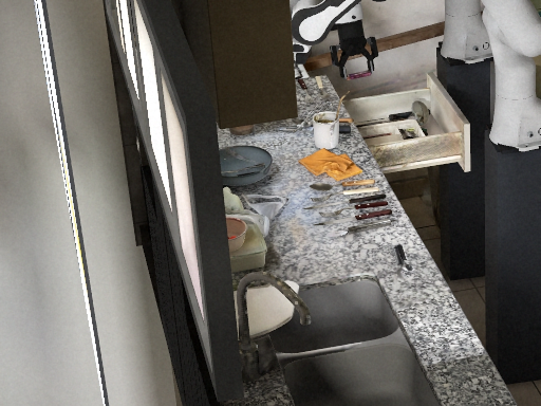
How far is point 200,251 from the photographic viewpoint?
2592 millimetres

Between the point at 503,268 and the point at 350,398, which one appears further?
the point at 503,268

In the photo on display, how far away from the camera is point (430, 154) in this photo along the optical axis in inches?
177.53

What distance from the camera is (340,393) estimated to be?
3512 millimetres

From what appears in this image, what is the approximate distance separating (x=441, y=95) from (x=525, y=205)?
0.526 meters

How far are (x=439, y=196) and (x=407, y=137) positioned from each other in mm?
739

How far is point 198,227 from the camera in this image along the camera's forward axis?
8.405 ft

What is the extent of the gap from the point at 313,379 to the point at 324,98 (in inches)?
51.15

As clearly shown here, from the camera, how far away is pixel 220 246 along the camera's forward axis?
2588 millimetres

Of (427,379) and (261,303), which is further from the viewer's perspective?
(261,303)

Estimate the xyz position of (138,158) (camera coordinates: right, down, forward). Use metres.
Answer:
(-0.462, -0.158, 5.337)

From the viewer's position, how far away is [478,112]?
483.6 cm

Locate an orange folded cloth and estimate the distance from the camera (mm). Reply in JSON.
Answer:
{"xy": [325, 162], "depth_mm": 4188}

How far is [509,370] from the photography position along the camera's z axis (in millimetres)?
4579

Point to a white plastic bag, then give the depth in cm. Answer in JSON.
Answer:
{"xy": [264, 224], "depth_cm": 388.9}

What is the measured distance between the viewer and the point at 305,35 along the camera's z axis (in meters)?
3.933

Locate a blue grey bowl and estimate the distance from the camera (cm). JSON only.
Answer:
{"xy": [247, 153], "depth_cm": 425.6}

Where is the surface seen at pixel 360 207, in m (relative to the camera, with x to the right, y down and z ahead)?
(0.236, 0.012, 3.974)

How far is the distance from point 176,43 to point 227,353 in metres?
0.560

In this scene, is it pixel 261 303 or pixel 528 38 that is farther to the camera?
pixel 528 38

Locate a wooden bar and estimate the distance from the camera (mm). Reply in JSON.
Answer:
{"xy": [430, 33], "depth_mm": 5034}
